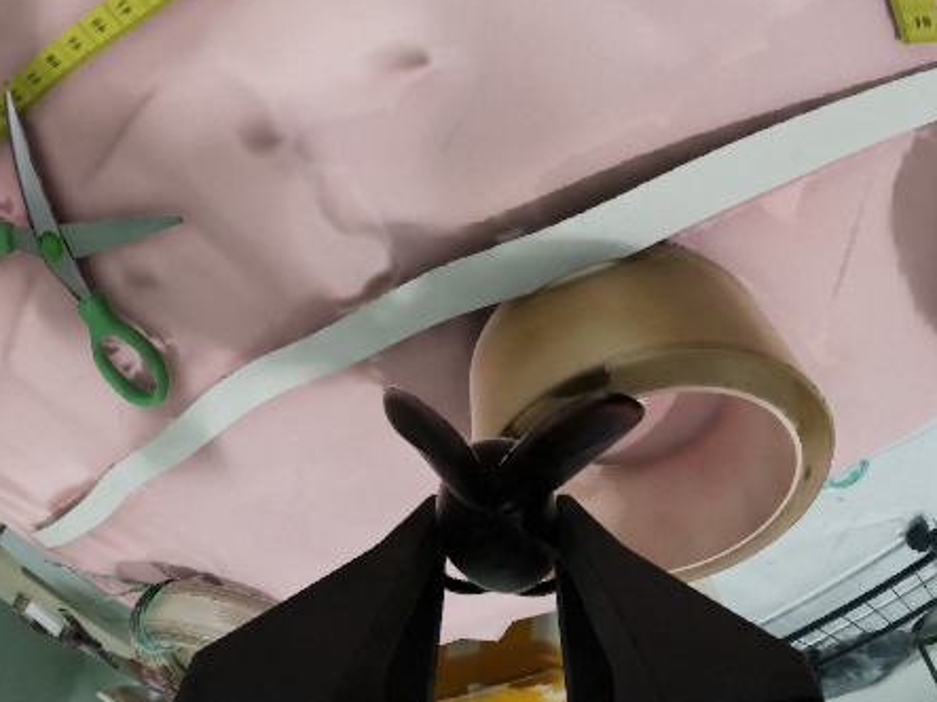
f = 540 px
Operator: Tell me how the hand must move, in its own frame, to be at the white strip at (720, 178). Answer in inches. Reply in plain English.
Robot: The fingertips will meet the white strip at (720, 178) after a gripper-frame move of 2.1 inches right, 3.0 inches up and 1.3 inches forward.
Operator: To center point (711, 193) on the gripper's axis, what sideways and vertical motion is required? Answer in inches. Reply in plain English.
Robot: To line the gripper up with point (711, 193) in its own frame, it should move 2.1 inches right and 2.8 inches up.
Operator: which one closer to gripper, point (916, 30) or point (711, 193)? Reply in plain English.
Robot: Point (711, 193) is the closer one.
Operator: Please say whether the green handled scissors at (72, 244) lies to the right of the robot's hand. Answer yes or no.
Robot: No
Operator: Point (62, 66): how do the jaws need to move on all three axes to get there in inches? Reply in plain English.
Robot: You'd move 4.8 inches left, 4.8 inches up and 1.2 inches forward.
